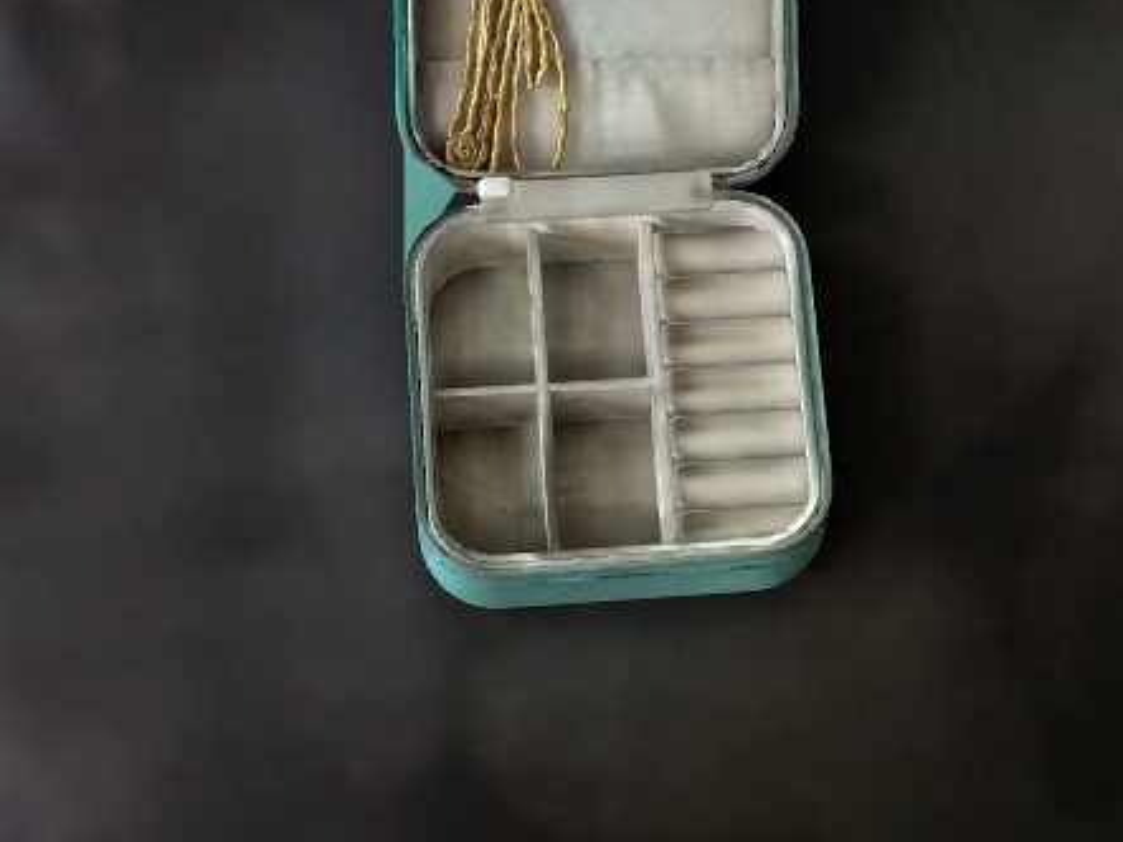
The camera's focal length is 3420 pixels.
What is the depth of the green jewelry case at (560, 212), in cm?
81.8
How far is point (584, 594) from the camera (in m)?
0.801
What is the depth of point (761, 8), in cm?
84.5
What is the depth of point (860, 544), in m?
0.824
